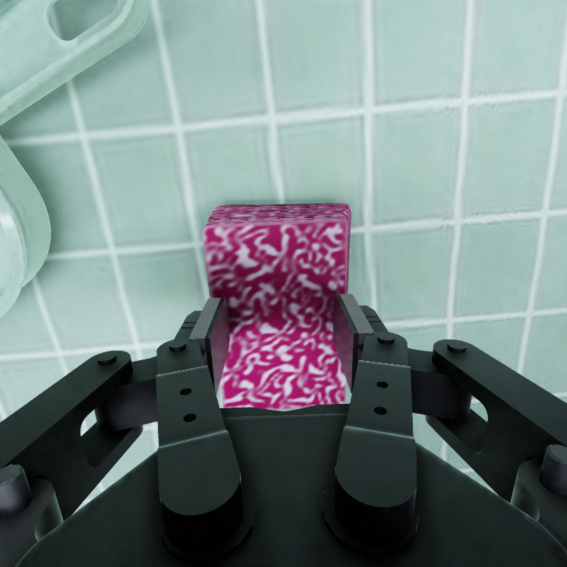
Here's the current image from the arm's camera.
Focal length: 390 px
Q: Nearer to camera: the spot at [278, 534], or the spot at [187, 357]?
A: The spot at [278, 534]
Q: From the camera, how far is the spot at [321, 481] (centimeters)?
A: 6.7 centimeters
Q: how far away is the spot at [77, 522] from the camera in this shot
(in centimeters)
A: 6.1 centimeters
